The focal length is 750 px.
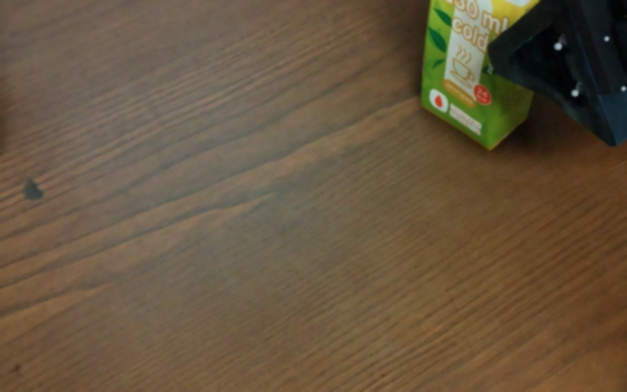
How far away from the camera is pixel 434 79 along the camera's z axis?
0.440m

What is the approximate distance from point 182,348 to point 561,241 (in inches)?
8.22

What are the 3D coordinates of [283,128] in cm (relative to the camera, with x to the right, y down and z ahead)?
(-1.8, -4.1, 45.9)

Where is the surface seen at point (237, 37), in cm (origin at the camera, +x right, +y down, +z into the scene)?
(-5.1, -10.6, 50.6)

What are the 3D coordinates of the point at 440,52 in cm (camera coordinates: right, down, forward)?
(7.1, -8.0, 42.1)

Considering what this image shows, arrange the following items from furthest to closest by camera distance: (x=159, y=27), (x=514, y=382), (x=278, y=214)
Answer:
(x=159, y=27)
(x=278, y=214)
(x=514, y=382)

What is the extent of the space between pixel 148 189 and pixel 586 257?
9.70 inches

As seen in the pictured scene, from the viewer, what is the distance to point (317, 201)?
428 millimetres

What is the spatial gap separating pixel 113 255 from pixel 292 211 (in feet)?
0.333

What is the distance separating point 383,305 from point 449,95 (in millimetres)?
132

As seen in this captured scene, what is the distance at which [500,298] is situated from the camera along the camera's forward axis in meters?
0.389

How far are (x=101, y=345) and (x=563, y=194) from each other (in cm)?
26.4

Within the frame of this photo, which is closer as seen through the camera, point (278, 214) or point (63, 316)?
point (63, 316)

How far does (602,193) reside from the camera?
1.392ft

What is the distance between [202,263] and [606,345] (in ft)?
0.694

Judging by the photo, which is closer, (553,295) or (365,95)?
(553,295)

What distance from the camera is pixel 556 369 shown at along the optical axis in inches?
14.43

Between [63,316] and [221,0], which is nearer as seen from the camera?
[63,316]

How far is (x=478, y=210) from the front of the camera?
421 mm

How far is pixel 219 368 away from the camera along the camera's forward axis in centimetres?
37.3

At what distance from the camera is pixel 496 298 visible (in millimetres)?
389

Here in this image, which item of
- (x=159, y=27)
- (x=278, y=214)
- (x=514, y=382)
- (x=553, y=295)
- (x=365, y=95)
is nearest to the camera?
(x=514, y=382)

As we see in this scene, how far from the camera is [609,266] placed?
0.398 meters
